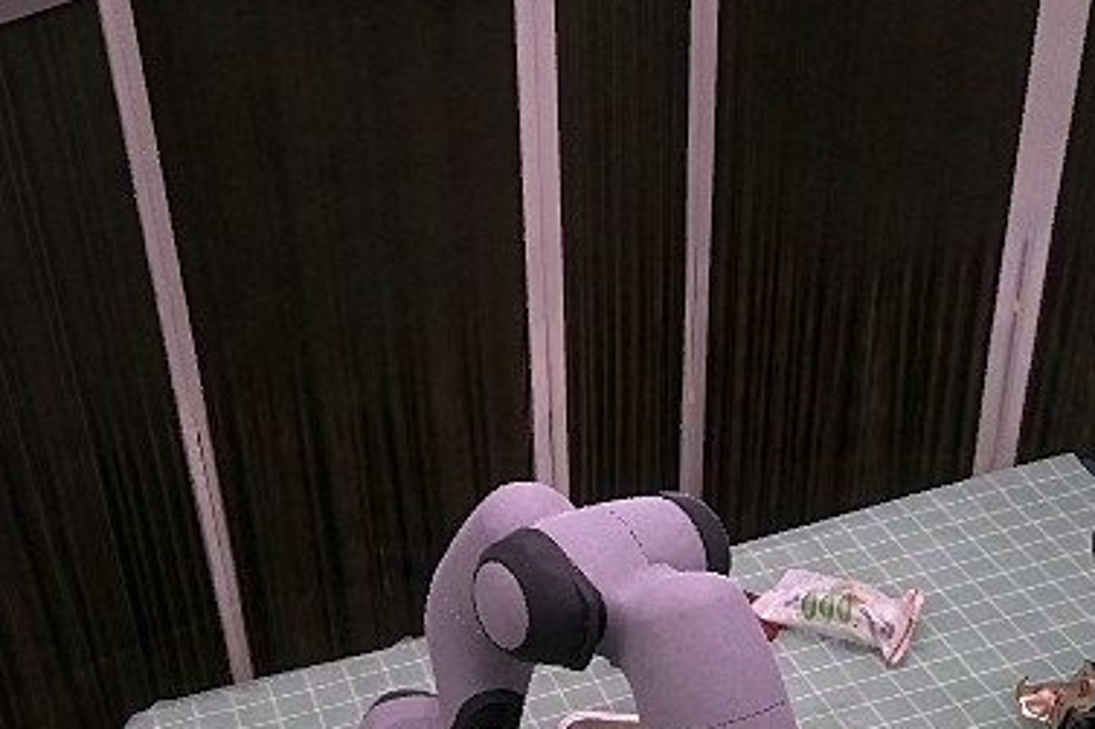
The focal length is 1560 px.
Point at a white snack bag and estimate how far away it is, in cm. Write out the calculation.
Location: (779, 605)
Endpoints: (778, 583), (911, 627)
Size in pixels = sqrt((911 - 778)**2 + (627 - 583)**2) = 140 px
Real size ~ 17.8 cm
Distance from the camera = focal length * real size / size in pixels = 1560 * 17.8 / 140 = 198.3 cm
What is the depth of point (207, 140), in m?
1.917
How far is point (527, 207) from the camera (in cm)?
187.0
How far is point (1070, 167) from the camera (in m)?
2.085
